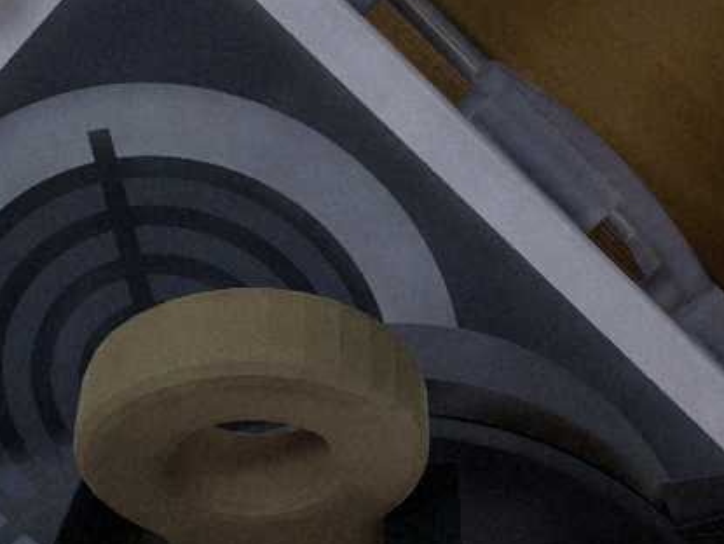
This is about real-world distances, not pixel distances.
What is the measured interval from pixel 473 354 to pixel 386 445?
11.6cm

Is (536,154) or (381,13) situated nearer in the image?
(536,154)

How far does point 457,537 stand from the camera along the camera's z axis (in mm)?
103

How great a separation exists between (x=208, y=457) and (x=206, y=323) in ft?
0.062

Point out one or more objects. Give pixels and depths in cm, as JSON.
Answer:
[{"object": "wooden utensil", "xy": [283, 497], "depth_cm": 10.4}]

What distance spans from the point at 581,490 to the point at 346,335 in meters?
0.160

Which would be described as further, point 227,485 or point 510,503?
point 510,503

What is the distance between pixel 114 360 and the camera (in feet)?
0.304

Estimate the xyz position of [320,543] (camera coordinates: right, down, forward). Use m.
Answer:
(-0.004, 0.024, 0.107)

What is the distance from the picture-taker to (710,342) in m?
0.287

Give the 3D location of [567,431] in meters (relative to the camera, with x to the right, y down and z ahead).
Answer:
(0.032, 0.025, 0.186)

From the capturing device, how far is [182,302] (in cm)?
9.2

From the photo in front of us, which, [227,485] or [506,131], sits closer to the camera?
[227,485]

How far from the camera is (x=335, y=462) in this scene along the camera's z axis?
9.9 cm

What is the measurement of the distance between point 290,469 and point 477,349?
0.366 feet

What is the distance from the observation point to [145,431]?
0.093 metres

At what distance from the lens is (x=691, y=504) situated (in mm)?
184

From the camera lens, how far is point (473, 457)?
0.785 feet
